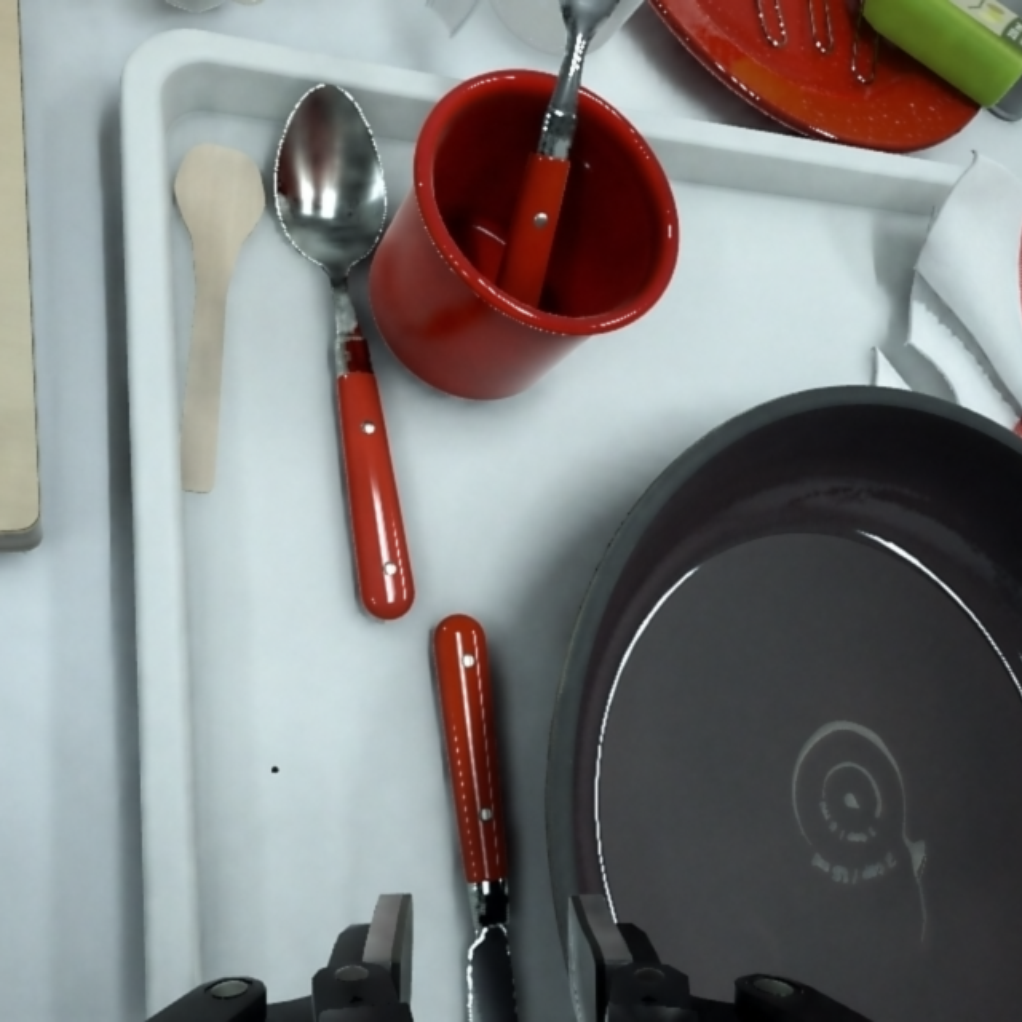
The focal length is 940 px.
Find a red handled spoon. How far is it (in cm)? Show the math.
Location: (344, 163)
Endpoints: (318, 86), (377, 617)
Size in pixels = √((377 - 318)² + (617 - 86)²) = 534 px
Real size ≈ 19.3 cm
Distance = focal length · real size / size in pixels = 940 · 19.3 / 534 = 34.0 cm
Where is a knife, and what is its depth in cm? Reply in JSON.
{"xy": [473, 685], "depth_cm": 31.6}
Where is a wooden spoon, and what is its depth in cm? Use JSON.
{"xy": [224, 194], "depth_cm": 33.9}
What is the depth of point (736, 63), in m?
0.439
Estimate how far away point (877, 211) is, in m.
0.468
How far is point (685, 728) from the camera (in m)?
0.349
